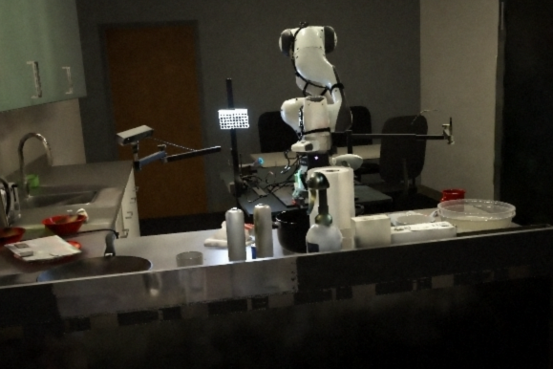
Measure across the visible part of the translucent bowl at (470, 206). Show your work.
True size ~ 24.8 cm
Edges: (440, 209), (515, 209)
Apparent size = 515 - 440 = 75 px
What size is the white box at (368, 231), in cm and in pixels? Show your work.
True size ~ 10.9 cm
Edges: (350, 233), (390, 229)
Apparent size = sqrt((390 - 350)**2 + (233 - 229)**2) = 40 px
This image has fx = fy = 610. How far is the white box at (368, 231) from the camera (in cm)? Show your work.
Depth = focal length * true size / apparent size = 610 * 10.9 / 40 = 166.2 cm
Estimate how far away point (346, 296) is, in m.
1.662
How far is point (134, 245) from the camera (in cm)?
221.3
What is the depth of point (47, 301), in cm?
151.9
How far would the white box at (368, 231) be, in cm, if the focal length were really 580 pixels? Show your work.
Depth = focal length * true size / apparent size = 580 * 10.9 / 40 = 158.1 cm
